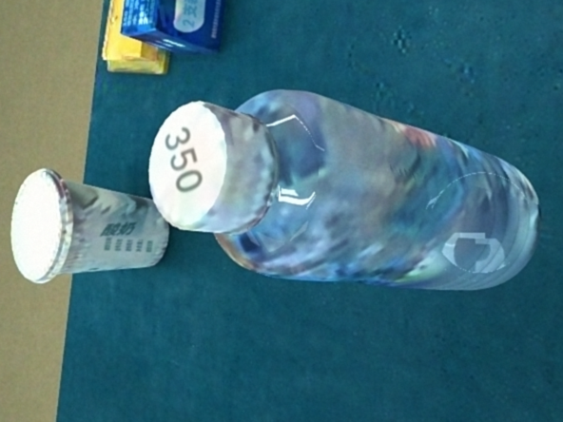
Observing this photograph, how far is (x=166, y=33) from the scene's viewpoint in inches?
15.33

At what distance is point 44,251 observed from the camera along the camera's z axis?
0.382 meters

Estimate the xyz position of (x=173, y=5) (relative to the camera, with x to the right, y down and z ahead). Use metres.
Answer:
(-0.072, -0.137, 0.391)

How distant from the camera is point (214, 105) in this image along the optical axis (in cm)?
14.6

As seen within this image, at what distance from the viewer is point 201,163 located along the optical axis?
5.66 inches

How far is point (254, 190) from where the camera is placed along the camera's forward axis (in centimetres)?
14.5

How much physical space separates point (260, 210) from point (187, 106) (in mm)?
32

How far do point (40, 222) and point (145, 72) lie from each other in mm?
158

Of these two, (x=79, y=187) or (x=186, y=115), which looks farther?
(x=79, y=187)

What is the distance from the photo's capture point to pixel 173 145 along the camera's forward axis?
0.498 feet

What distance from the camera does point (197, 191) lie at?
144 mm

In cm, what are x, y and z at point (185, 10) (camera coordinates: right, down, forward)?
(-6.5, -13.6, 39.8)

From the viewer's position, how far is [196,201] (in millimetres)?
144

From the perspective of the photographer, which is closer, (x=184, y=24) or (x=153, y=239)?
(x=184, y=24)

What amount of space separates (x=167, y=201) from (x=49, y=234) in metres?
0.257

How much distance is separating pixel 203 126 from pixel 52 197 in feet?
0.882

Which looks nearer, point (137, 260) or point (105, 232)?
point (105, 232)
